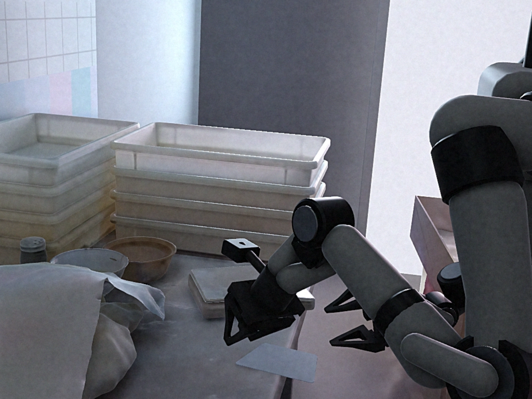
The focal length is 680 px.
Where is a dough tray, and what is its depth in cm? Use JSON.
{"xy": [197, 214], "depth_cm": 151.4}
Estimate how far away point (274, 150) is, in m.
1.720
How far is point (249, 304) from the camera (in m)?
0.925
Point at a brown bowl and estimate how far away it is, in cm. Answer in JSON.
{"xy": [154, 272], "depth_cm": 137.9}
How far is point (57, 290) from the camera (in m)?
1.020
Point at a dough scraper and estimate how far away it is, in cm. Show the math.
Pixel: (295, 359)
Opposite edges: (249, 352), (315, 369)
Apparent size = sqrt((315 - 249)^2 + (369 - 352)^2) = 68 px
Real size ≈ 11.5 cm
Depth = focal length * real size / apparent size = 680 * 11.5 / 68 = 115.0 cm
